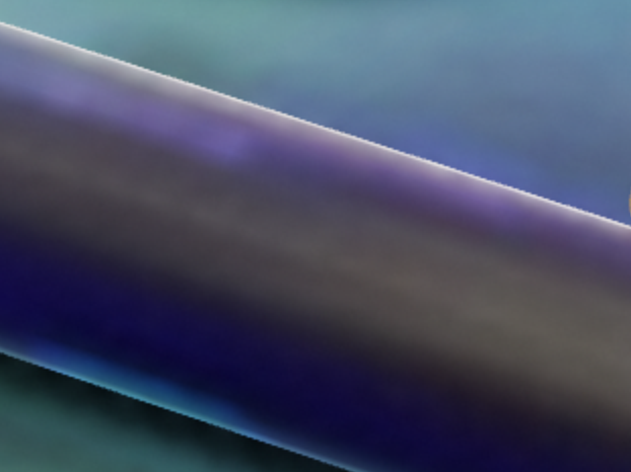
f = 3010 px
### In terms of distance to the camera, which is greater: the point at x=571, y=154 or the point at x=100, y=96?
the point at x=571, y=154

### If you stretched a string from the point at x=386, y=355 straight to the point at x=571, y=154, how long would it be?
roughly 87mm

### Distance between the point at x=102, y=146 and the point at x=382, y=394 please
roughly 36mm

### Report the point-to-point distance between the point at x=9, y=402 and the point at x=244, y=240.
roughly 33mm

